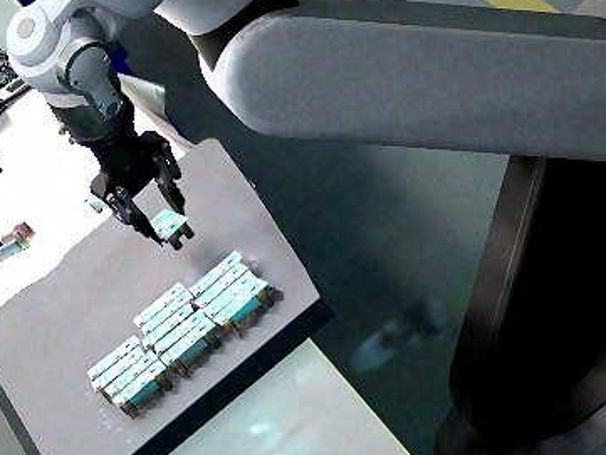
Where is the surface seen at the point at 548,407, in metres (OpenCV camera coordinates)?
(0.278, 0.204, 4.914)

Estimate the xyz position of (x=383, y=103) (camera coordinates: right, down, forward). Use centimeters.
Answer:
(8.9, -13.7, 476.6)

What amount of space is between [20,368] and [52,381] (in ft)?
0.352

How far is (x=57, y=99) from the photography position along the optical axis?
4309mm

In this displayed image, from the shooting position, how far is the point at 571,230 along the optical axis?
15.978 ft

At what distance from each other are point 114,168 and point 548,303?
0.701 meters

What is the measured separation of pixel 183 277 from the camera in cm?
448.0

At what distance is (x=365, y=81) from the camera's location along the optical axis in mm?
4756

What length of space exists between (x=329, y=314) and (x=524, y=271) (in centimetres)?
71.8

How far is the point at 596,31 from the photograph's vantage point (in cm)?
485.7

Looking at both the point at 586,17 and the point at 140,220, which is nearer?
the point at 140,220

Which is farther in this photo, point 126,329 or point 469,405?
point 469,405

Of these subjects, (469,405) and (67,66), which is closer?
(67,66)

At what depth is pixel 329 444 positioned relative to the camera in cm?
394.5

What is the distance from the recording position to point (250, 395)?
4.167 metres

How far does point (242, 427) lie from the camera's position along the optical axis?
411.6 centimetres

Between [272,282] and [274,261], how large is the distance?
51mm
